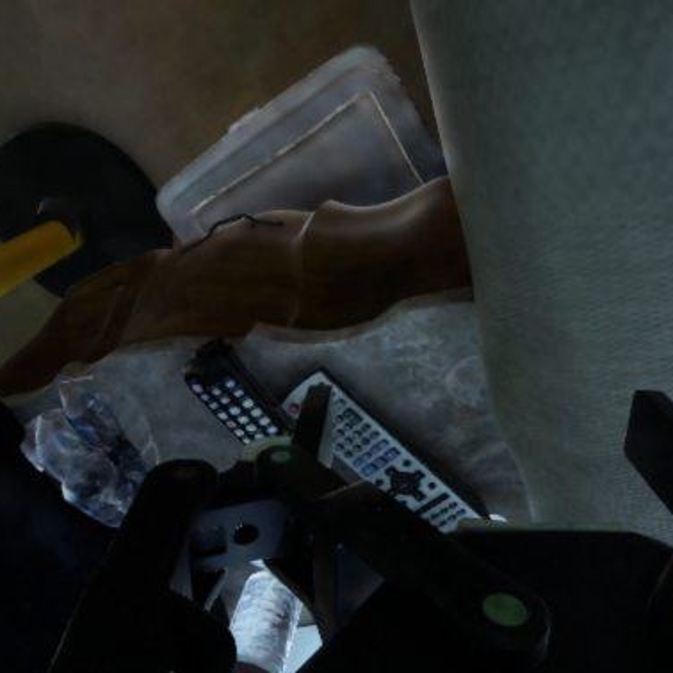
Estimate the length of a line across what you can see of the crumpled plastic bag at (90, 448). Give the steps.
Actual size ≈ 10.0 cm
Edge pixels: (62, 488), (131, 392)
Apparent size = √((131 - 62)² + (488 - 392)²) = 118 px
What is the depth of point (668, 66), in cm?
15.3
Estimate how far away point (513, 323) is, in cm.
25.1
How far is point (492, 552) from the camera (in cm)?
9.0
